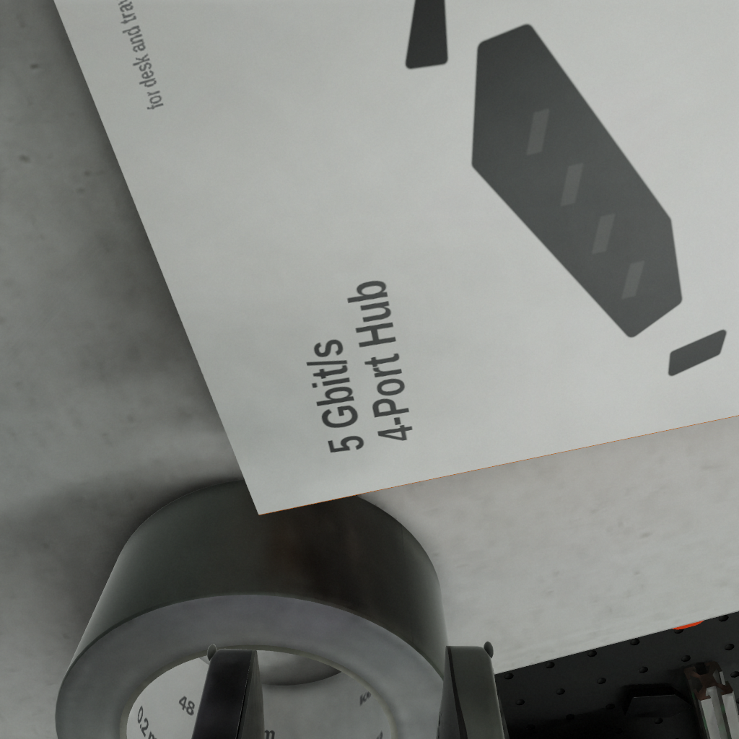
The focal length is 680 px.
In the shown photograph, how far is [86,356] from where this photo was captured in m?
0.196

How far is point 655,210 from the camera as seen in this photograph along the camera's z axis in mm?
137

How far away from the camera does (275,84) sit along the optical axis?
126 millimetres

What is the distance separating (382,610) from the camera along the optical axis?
18.1 centimetres

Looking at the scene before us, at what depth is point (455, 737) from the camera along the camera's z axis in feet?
0.322

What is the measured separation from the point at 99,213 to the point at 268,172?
0.223 feet

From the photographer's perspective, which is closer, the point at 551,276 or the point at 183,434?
the point at 551,276

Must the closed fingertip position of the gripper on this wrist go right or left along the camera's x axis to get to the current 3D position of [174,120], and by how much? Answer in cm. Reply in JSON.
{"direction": "left", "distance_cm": 3.3}

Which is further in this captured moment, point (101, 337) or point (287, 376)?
point (101, 337)

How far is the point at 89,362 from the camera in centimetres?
19.7

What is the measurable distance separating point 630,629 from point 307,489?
0.500 feet

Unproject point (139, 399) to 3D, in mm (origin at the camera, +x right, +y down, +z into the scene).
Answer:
(-69, 9, 203)

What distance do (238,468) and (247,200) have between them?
10.4 centimetres

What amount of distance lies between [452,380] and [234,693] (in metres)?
0.080

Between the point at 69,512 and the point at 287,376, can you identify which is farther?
the point at 69,512

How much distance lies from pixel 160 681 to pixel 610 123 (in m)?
0.213

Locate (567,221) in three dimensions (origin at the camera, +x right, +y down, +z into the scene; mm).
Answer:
(40, -30, 138)

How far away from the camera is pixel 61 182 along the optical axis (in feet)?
0.571

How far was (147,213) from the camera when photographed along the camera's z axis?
0.136 meters

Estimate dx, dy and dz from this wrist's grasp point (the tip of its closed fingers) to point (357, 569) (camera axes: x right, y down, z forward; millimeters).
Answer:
(0, 1, 75)

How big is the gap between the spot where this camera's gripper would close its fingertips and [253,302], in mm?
78

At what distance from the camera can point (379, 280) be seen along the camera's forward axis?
0.143 meters

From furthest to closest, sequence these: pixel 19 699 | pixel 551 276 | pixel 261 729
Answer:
pixel 19 699, pixel 551 276, pixel 261 729

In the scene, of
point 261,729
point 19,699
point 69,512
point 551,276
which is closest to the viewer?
point 261,729

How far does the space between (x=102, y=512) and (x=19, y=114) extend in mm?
122

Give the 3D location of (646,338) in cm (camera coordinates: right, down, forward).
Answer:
(6.1, -0.7, 15.0)

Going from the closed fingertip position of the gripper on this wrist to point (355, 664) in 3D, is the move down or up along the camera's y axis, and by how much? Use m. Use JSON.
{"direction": "down", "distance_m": 0.025}
